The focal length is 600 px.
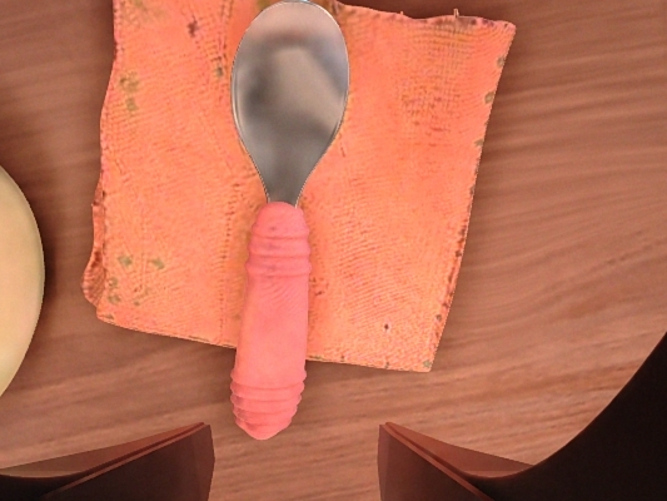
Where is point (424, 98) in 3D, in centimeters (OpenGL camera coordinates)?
(2.5, 4.1, -16.3)

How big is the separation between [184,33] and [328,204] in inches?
2.35

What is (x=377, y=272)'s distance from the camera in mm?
180

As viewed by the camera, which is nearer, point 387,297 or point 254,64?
point 254,64

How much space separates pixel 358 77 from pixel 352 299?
0.064m

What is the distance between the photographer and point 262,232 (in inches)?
6.53

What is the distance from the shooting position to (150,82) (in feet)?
0.522

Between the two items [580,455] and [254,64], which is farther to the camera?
[254,64]

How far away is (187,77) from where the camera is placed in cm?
15.9

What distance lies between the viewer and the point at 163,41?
6.14 inches

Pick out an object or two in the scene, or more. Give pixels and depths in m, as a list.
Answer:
- spoon (275, 102): 0.162 m

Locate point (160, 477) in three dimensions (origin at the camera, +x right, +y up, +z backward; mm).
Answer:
(-26, -34, -89)

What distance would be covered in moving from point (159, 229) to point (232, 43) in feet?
0.182

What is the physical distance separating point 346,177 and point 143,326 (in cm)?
7.6

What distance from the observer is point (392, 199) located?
0.568 ft

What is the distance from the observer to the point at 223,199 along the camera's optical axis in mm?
171

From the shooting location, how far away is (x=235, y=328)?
0.183 metres

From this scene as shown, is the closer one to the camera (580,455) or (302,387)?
(580,455)
